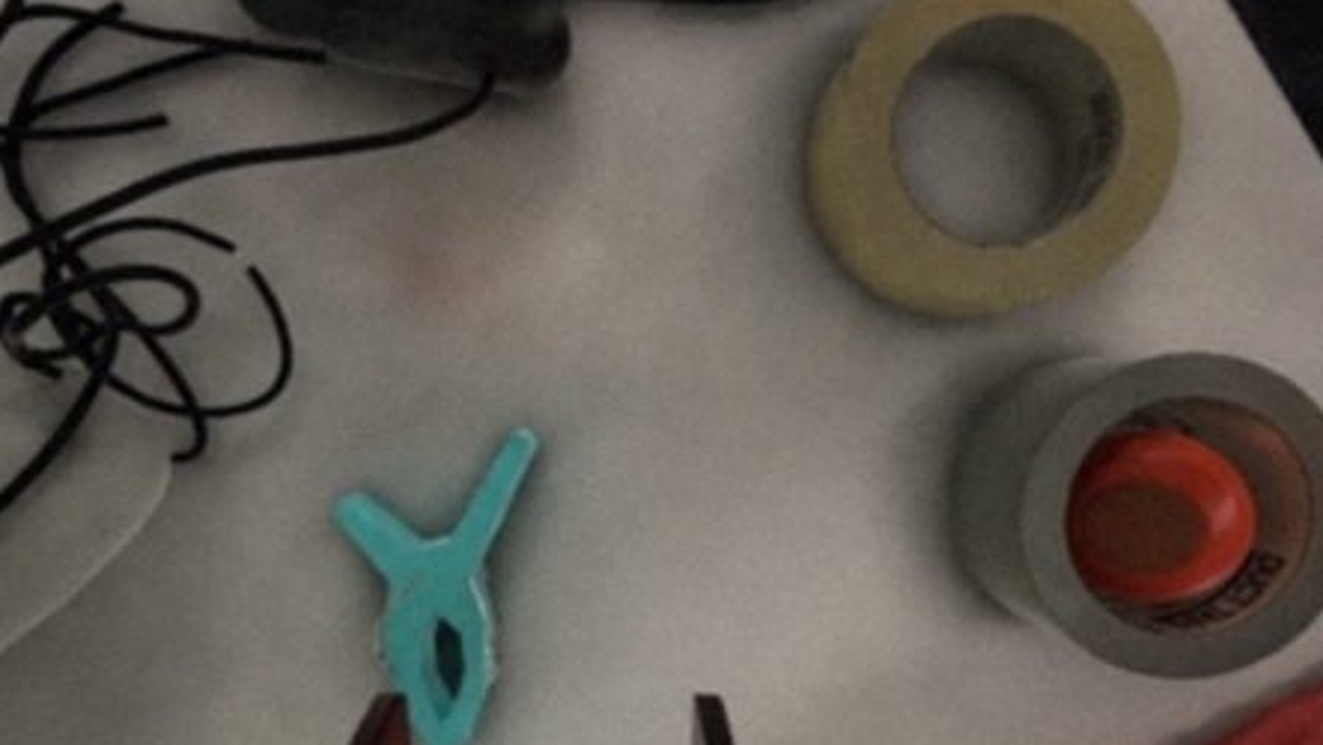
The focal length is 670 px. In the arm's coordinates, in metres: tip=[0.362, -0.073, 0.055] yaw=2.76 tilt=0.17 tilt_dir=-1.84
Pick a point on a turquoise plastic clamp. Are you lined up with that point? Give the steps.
Turquoise plastic clamp: pixel (418, 576)
Spot straight below the gripper: (575, 595)
Gap right in the image ~ -0.055 m
Gap up in the image ~ 0.013 m
Image right, in the arm's axes = (cos(yaw), sin(yaw)) = (cos(2.76), sin(2.76)) = (-0.928, 0.372)
Image up, in the arm's axes = (-sin(yaw), cos(yaw)) = (-0.372, -0.928)
Move = gap right * image right + gap up * image up = -0.055 * (-0.928, 0.372) + 0.013 * (-0.372, -0.928) = (0.046, -0.033) m
Target = tip + move = (0.362, -0.073) + (0.046, -0.033) = (0.408, -0.106) m
Length of the move = sqrt(0.046**2 + (-0.033)**2) = 0.057 m
Lined up (within 0.02 m)? 0.057 >= 0.02, so no
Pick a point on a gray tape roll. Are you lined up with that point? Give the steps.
Gray tape roll: pixel (1038, 439)
Spot straight below the gripper: (575, 595)
Gap right in the image ~ 0.148 m
Gap up in the image ~ 0.065 m
Image right, in the arm's axes = (cos(yaw), sin(yaw)) = (cos(2.76), sin(2.76)) = (-0.928, 0.372)
Image up, in the arm's axes = (-sin(yaw), cos(yaw)) = (-0.372, -0.928)
Move = gap right * image right + gap up * image up = 0.148 * (-0.928, 0.372) + 0.065 * (-0.372, -0.928) = (-0.162, -0.005) m
Target = tip + move = (0.362, -0.073) + (-0.162, -0.005) = (0.200, -0.078) m
Length of the move = sqrt((-0.162)**2 + (-0.005)**2) = 0.162 m
Lined up (within 0.02 m)? 0.162 >= 0.02, so no
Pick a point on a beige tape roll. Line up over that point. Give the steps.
Beige tape roll: pixel (972, 16)
Spot straight below the gripper: (575, 595)
Gap right in the image ~ 0.131 m
Gap up in the image ~ 0.201 m
Image right, in the arm's axes = (cos(yaw), sin(yaw)) = (cos(2.76), sin(2.76)) = (-0.928, 0.372)
Image up, in the arm's axes = (-sin(yaw), cos(yaw)) = (-0.372, -0.928)
Move = gap right * image right + gap up * image up = 0.131 * (-0.928, 0.372) + 0.201 * (-0.372, -0.928) = (-0.196, -0.138) m
Target = tip + move = (0.362, -0.073) + (-0.196, -0.138) = (0.166, -0.211) m
Length of the move = sqrt((-0.196)**2 + (-0.138)**2) = 0.240 m
Already lined up (within 0.02 m)? 0.240 >= 0.02, so no
